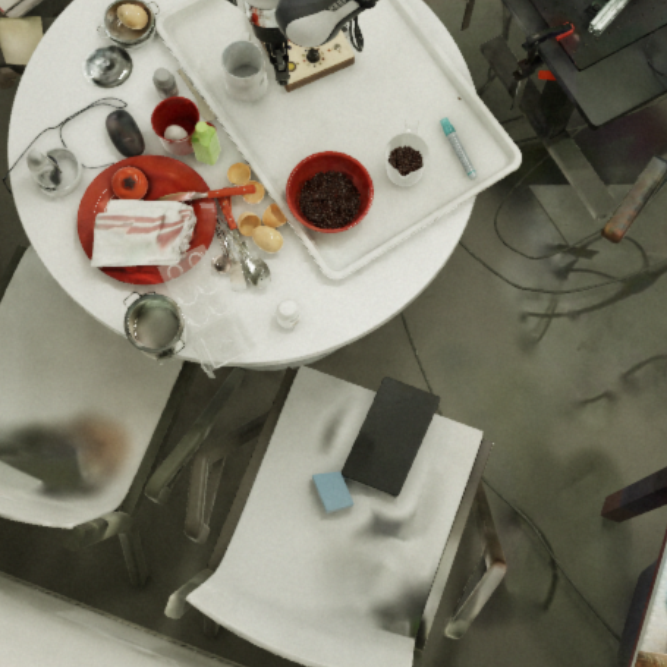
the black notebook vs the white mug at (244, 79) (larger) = the black notebook
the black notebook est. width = 0.4 ft
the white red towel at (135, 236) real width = 0.3 ft
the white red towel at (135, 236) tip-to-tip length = 0.5 ft
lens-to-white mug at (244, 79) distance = 6.7 ft
